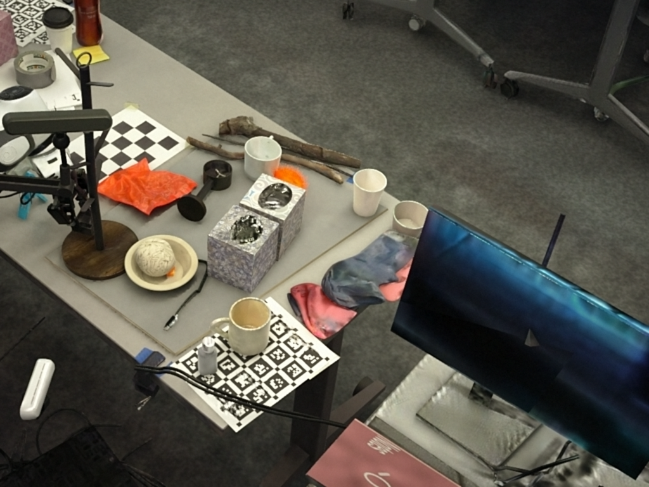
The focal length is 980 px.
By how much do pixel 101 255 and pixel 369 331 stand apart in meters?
1.11

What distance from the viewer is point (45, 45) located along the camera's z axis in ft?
8.82

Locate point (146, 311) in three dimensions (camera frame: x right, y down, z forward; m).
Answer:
(-0.379, 0.144, 2.090)

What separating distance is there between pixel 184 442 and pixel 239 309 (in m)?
0.84

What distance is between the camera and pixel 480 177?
3.57m

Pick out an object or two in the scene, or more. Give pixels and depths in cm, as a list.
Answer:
- patterned tissue box [231,244]: 206.6 cm
- dark stand [114,240]: 219.9 cm
- brown wooden branch [241,121]: 247.2 cm
- monitor [506,356]: 175.7 cm
- cream mug [242,314]: 205.6 cm
- dark blue-grey cloth [350,284]: 215.1 cm

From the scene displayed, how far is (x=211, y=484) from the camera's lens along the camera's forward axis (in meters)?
2.65

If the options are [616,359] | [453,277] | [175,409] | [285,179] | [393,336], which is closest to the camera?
[616,359]

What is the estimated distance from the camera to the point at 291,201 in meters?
2.16

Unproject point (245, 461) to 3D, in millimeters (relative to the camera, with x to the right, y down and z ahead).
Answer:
(-218, 602, 2709)

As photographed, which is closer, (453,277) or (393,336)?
(453,277)

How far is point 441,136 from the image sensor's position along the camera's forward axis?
12.162ft

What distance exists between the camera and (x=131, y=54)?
269.2 centimetres

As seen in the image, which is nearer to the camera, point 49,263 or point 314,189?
point 49,263

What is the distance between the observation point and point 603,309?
157.2cm

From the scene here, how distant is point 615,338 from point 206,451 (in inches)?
57.09

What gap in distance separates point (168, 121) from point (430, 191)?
1260 millimetres

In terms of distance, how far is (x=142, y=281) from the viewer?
6.886ft
